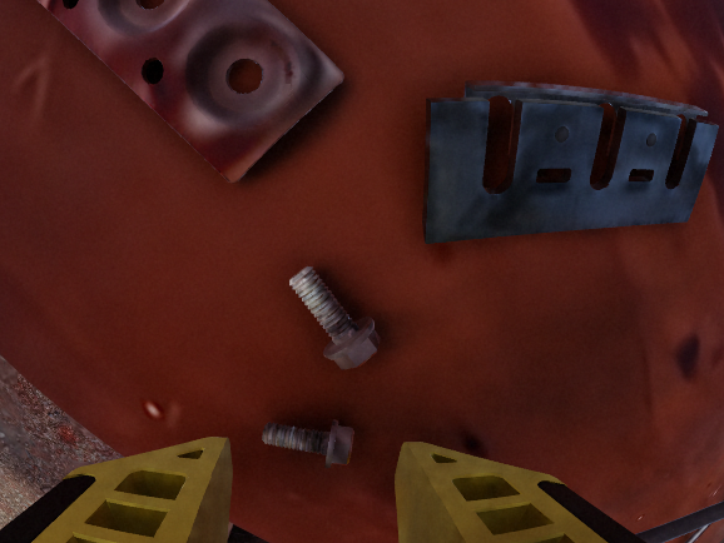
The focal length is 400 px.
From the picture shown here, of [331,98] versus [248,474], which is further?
[248,474]

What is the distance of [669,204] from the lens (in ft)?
0.27

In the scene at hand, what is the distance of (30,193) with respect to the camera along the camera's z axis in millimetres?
66

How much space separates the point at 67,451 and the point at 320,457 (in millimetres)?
1410

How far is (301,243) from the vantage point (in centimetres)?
8.0

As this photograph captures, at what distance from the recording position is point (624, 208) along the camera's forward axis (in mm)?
82

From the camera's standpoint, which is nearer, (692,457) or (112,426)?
(112,426)

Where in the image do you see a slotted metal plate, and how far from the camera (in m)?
[460,125], 0.066 m

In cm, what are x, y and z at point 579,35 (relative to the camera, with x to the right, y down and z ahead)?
(5.0, -5.2, 7.1)

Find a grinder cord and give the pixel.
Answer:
(695, 521)

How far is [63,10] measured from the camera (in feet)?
0.17

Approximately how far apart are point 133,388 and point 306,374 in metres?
0.04

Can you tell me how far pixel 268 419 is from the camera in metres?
0.09

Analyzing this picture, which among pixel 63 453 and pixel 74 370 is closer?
pixel 74 370

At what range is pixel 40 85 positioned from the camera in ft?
0.19

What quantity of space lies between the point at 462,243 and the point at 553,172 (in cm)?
2.7

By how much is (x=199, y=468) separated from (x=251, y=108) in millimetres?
67

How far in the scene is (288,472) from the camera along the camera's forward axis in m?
0.10

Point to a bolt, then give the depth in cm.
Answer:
[341, 436], 8.8 cm

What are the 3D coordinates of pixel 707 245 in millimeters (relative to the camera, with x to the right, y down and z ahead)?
(110, -9, 95)
